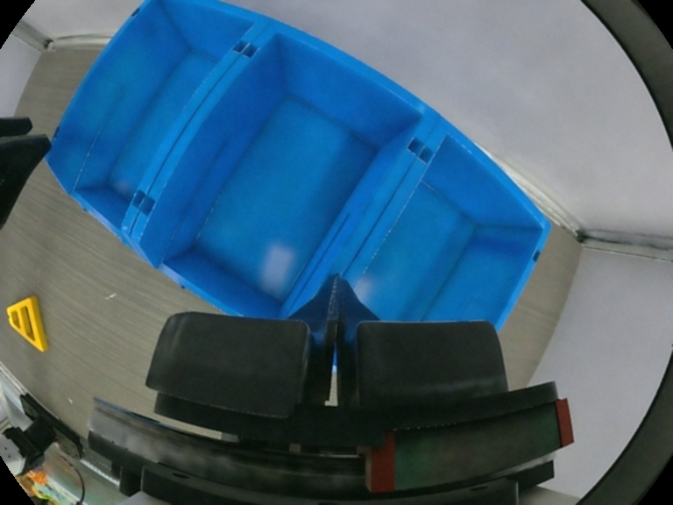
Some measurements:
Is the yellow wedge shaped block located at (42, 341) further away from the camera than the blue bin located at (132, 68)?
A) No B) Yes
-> B
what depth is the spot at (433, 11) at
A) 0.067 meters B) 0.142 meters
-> B
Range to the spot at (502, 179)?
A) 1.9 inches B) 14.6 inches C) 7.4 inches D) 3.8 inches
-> C
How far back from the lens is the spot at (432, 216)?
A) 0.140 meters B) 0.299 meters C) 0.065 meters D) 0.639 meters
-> B
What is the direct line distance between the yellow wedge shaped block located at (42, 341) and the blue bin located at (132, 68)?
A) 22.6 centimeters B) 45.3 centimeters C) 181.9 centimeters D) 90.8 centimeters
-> B
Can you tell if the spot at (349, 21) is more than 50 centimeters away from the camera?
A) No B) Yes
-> A
